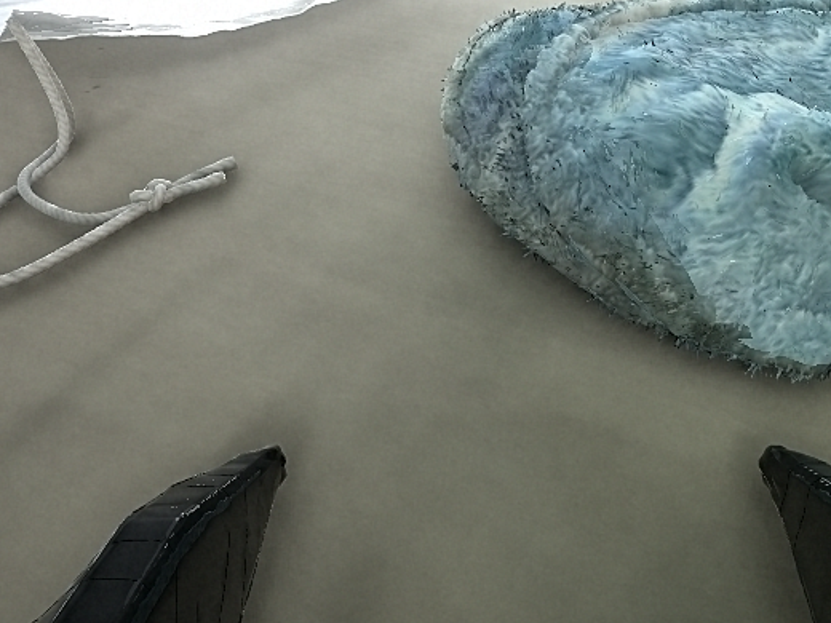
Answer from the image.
1. What is the current distance between the fingertips and the blue towel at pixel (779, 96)?
8.5cm.
2. How far away from the viewer does the spot at pixel (390, 64) sit?
24.0cm.
3. Where's the spot at pixel (47, 484) relative to the claw, left or right?
Left.
4. Up or down relative to the camera picture to get the arm pointing at the spot at pixel (390, 64)?
Up.
5. What's the gripper-frame vertical offset between the gripper's line and the spot at pixel (47, 484)?
1.2cm down.
6. How much left-right adjustment before the fingers are lined up with the spot at pixel (390, 64)?
4.3cm left.
7. If the hand keeps moving straight where it points, how far until the fingertips are level with the spot at pixel (47, 484)?
0.8cm.
